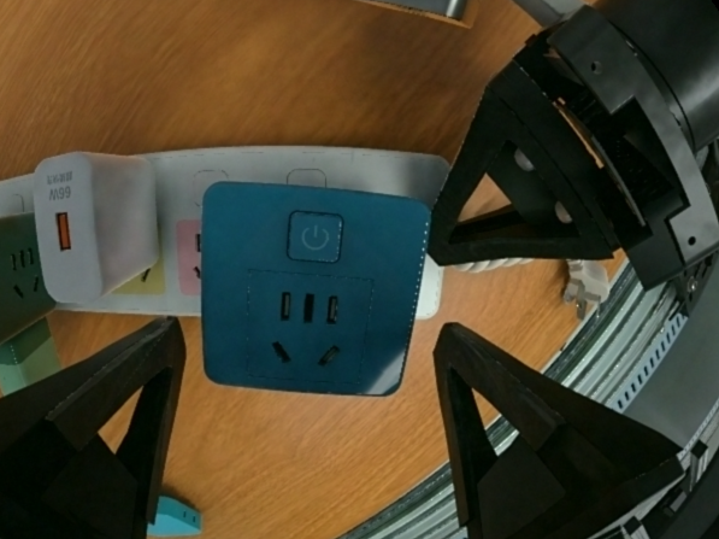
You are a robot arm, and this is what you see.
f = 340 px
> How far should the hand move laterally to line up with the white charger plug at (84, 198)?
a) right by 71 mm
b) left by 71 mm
b
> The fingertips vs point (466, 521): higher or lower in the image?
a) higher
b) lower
a
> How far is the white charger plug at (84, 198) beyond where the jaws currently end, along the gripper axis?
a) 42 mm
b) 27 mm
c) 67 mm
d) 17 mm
d
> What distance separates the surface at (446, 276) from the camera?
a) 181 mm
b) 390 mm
a
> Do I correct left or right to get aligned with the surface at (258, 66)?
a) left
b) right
a
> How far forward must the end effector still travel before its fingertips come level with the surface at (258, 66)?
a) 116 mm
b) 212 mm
a
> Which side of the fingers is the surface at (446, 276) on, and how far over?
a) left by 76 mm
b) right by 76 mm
b
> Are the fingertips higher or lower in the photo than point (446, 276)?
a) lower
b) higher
a
